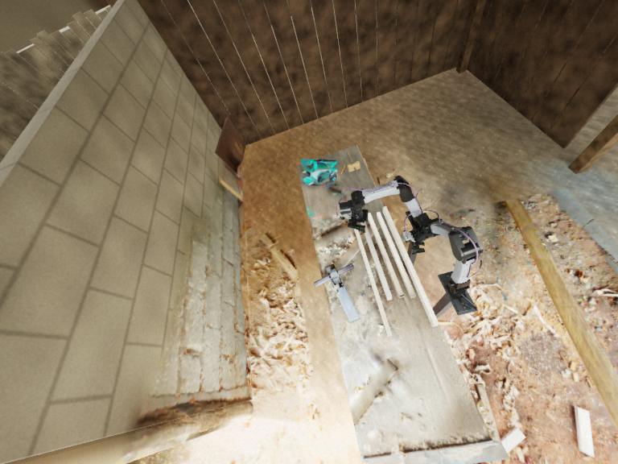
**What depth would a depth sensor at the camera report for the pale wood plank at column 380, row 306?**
1.25 m

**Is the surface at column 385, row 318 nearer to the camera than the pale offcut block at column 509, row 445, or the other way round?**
the surface at column 385, row 318

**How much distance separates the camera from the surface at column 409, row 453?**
0.98 m

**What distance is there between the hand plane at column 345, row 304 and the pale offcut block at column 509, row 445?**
1.44 m

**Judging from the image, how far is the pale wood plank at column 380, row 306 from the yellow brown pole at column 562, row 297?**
1.27 m

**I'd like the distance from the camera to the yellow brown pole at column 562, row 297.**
1.48 m

